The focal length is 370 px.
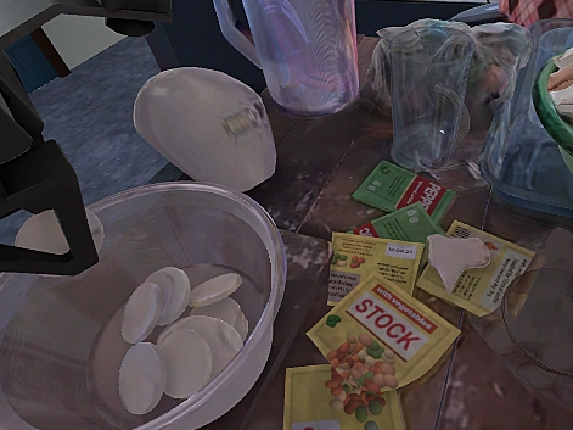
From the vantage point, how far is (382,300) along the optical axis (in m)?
0.286

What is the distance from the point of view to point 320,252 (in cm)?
32.9

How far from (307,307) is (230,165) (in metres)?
0.157

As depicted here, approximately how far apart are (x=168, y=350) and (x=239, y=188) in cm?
20.3

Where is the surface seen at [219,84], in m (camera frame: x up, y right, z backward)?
(0.107, -0.051, -0.347)

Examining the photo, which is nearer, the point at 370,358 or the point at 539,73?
the point at 370,358

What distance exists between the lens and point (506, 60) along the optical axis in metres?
0.406

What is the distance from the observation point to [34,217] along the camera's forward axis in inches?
9.40

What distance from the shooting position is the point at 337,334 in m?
0.275

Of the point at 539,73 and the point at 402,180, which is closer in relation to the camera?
the point at 539,73

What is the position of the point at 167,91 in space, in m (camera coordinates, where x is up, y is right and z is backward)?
(0.096, -0.091, -0.340)

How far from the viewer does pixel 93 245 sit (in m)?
0.205

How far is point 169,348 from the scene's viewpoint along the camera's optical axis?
0.805ft

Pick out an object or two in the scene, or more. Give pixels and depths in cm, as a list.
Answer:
- clear cup (419, 123): 35.5 cm
- red lid plastic jug (305, 40): 43.7 cm
- yellow sachet (370, 252): 32.5 cm

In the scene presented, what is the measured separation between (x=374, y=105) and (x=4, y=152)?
422 millimetres

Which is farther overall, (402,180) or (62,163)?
(402,180)

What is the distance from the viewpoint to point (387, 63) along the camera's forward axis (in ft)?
1.537

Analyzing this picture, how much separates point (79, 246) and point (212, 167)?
0.612 ft
